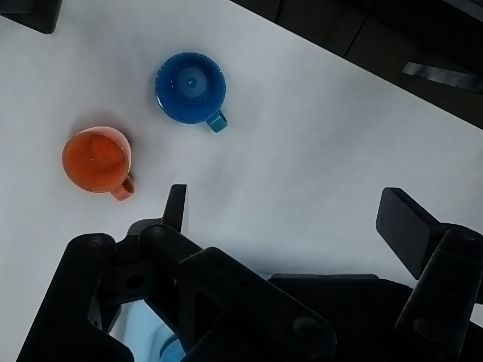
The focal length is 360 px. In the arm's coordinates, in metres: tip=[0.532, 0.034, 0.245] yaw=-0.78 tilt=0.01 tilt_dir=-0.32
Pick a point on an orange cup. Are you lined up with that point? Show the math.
Orange cup: pixel (87, 159)
Spot straight below the gripper: (244, 107)
Gap right in the picture ~ -0.152 m
Gap up in the picture ~ -0.051 m
Picture right, in the arm's axes = (cos(yaw), sin(yaw)) = (cos(-0.78), sin(-0.78)) = (0.711, -0.703)
Picture up, in the arm's axes = (-sin(yaw), cos(yaw)) = (0.703, 0.711)
Move = gap right * picture right + gap up * picture up = -0.152 * (0.711, -0.703) + (-0.051) * (0.703, 0.711) = (-0.144, 0.071) m
Target = tip + move = (0.532, 0.034) + (-0.144, 0.071) = (0.388, 0.105) m
Distance to move = sqrt((-0.144)**2 + 0.071**2) = 0.161 m
Lined up (within 0.02 m)? 0.161 >= 0.02, so no
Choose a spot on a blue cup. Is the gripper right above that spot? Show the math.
Blue cup: pixel (183, 94)
Spot straight below the gripper: (244, 107)
Gap right in the picture ~ -0.057 m
Gap up in the picture ~ 0.012 m
Picture right, in the arm's axes = (cos(yaw), sin(yaw)) = (cos(-0.78), sin(-0.78)) = (0.711, -0.703)
Picture up, in the arm's axes = (-sin(yaw), cos(yaw)) = (0.703, 0.711)
Move = gap right * picture right + gap up * picture up = -0.057 * (0.711, -0.703) + 0.012 * (0.703, 0.711) = (-0.032, 0.049) m
Target = tip + move = (0.532, 0.034) + (-0.032, 0.049) = (0.500, 0.083) m
Distance to move = sqrt((-0.032)**2 + 0.049**2) = 0.059 m
Lined up (within 0.02 m)? 0.059 >= 0.02, so no
